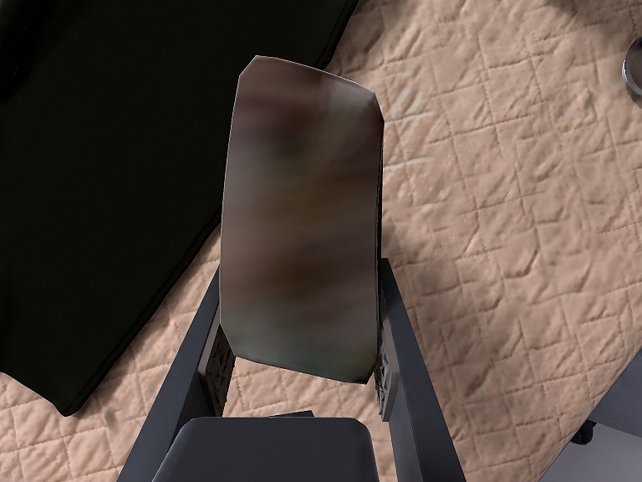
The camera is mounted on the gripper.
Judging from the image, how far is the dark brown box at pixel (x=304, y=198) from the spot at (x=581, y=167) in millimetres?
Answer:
238 millimetres
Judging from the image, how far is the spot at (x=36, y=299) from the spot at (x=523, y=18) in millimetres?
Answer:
389 millimetres
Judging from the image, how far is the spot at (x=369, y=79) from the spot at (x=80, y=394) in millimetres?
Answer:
291 millimetres
